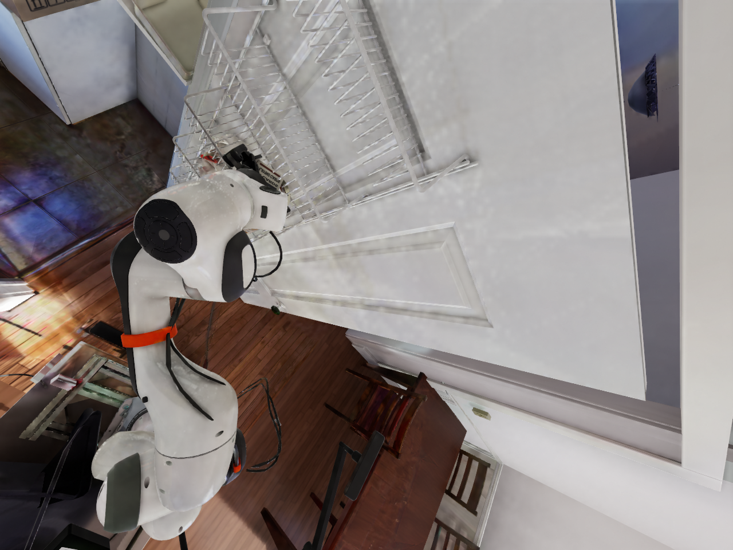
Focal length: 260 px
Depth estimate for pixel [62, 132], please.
About 137.4 centimetres
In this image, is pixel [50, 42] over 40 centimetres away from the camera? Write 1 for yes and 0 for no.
1
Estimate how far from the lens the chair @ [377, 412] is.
About 200.1 centimetres
